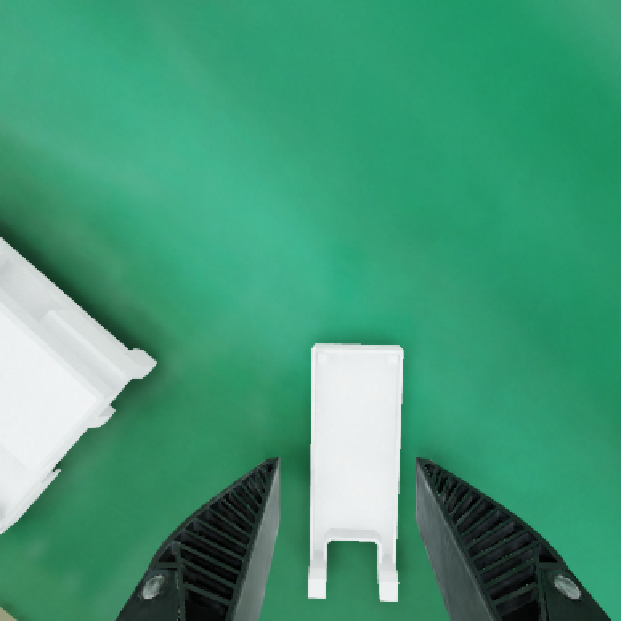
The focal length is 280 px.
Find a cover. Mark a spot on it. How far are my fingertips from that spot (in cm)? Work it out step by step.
Where the fingertips would meet: pixel (361, 478), depth ≈ 11.3 cm
Cover: pixel (355, 514), depth ≈ 12.5 cm
Forward = object depth - fingertip depth = 12.5 - 11.3 = 1.2 cm
Right of the fingertips ≈ -0.1 cm
Down from the fingertips ≈ 2.3 cm
Straight-line distance = sqrt(forward^2 + right^2 + down^2) = sqrt(1.2^2 + (-0.1)^2 + 2.3^2) = 2.6 cm
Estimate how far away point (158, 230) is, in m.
0.120
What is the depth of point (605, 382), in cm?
11.9
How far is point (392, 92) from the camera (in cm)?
11.3
